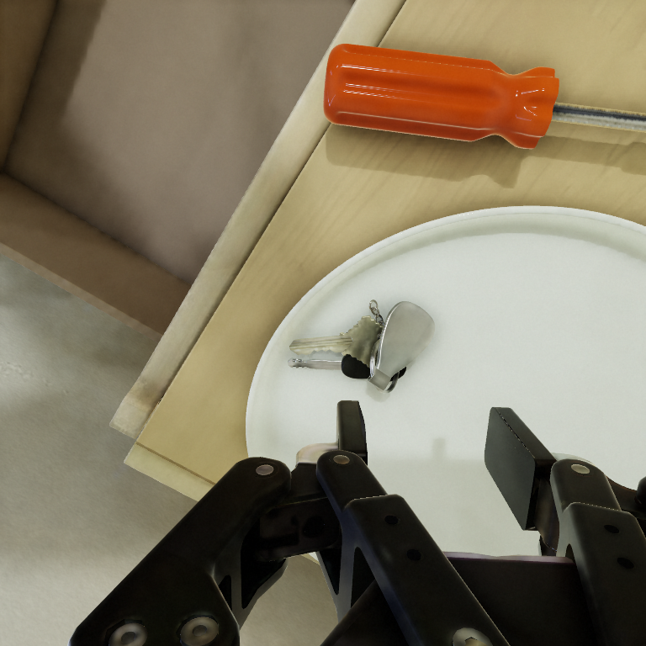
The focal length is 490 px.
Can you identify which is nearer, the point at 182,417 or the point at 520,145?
the point at 520,145

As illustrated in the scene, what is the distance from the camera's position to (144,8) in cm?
35.1

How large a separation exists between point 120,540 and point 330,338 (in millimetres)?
260

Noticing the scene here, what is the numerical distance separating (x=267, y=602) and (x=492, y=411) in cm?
33.3

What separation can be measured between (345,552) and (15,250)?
343mm

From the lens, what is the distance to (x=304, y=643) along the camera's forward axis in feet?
1.298

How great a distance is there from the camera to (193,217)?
1.363 feet

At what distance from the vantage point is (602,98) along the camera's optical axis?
0.200 meters

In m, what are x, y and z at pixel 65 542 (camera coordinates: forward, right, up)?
(0.352, -0.187, -0.159)

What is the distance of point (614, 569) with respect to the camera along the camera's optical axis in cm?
8.0

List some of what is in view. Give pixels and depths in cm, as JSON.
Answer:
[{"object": "keys", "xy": [414, 331], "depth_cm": 23.6}, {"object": "orange screwdriver", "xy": [394, 77], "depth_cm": 17.8}]

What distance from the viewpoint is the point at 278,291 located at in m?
0.251

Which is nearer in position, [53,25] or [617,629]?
[617,629]

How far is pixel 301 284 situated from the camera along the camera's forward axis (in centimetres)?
24.8

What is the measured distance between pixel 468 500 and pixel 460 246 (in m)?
0.160

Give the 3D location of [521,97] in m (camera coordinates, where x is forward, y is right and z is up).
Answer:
(0.179, 0.073, 0.083)

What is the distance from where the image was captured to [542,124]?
0.590 feet

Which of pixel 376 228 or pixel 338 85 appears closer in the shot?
pixel 338 85
